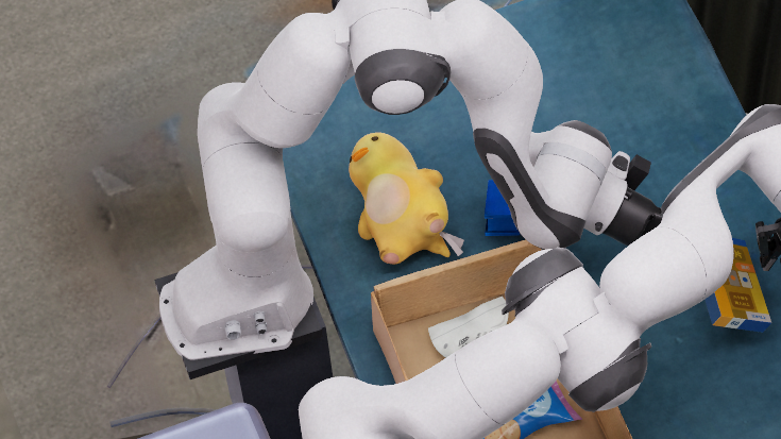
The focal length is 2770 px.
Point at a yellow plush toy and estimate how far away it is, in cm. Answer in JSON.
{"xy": [413, 213], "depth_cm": 402.9}
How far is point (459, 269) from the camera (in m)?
3.991
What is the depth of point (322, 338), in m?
4.078
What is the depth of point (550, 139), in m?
3.840
